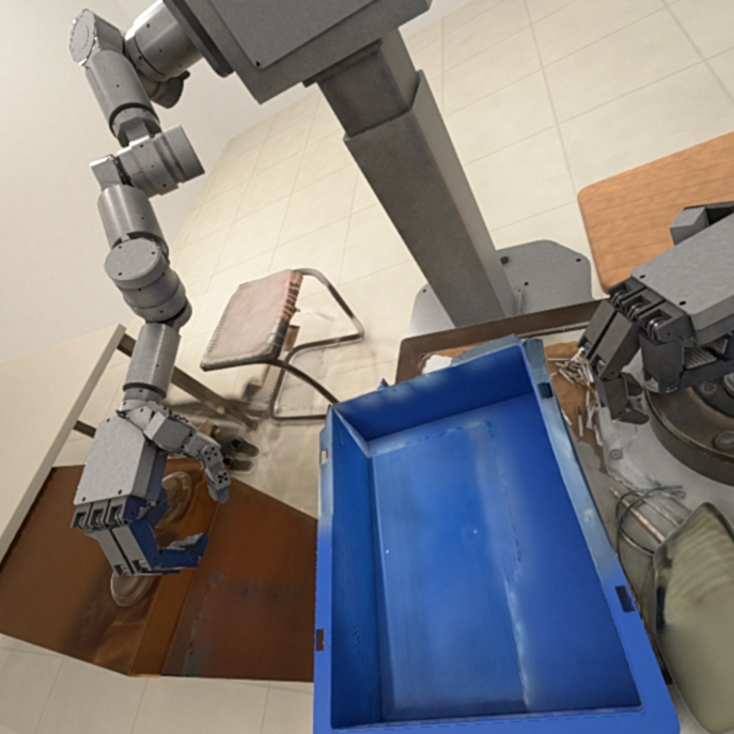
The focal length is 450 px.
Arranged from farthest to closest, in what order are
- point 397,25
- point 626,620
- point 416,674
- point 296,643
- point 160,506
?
point 296,643 > point 397,25 > point 160,506 > point 416,674 > point 626,620

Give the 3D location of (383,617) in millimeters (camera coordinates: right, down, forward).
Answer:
(20, 312, 546)

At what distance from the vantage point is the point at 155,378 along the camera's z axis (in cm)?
54.2

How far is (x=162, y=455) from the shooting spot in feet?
1.627

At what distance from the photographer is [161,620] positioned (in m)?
0.883

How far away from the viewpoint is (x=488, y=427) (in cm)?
62.4

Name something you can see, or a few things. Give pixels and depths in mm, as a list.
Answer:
- blue crate [502, 594]: 499 mm
- chair [268, 303]: 1720 mm

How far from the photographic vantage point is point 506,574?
0.509 meters

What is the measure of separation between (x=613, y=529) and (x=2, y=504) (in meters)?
1.618

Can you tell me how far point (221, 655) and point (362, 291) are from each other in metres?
1.698

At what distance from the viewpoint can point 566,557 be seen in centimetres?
49.2

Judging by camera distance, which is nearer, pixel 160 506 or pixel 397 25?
pixel 160 506

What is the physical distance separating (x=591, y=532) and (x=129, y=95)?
86.8 cm

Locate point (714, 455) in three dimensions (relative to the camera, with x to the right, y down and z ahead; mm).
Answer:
(342, 88, 433)

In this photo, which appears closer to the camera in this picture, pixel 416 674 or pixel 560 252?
pixel 416 674

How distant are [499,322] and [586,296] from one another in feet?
1.752

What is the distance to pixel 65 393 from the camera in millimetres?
1535

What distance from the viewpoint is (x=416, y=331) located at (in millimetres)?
1365
